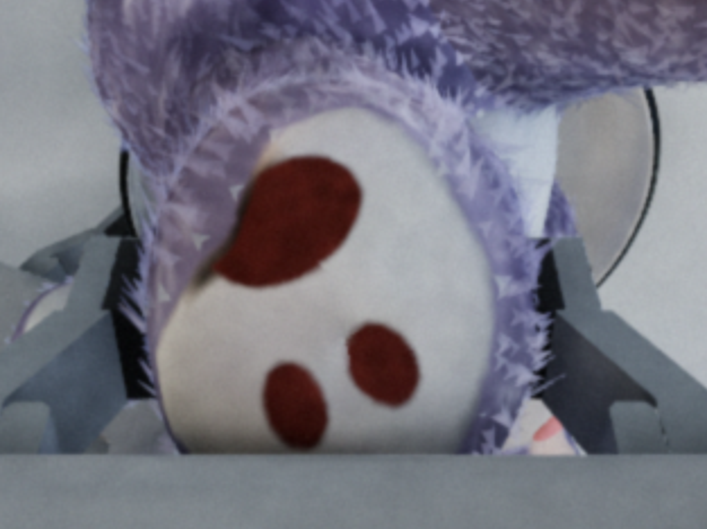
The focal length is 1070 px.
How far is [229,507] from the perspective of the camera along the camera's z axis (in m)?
0.109

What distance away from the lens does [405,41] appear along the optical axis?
19.9 centimetres

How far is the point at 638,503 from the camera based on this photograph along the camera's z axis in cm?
10.9

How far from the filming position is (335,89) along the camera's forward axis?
13.6 cm

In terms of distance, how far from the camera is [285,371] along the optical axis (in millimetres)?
121

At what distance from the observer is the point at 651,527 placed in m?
0.107

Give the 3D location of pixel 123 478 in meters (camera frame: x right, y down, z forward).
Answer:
(-0.024, 0.022, 0.113)

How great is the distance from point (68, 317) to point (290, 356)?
38 mm

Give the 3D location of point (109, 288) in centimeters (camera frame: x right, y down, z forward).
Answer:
(-3.3, 0.3, 14.7)

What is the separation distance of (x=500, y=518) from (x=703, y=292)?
0.366 meters

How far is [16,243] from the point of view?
0.432m

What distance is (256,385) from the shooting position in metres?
0.121
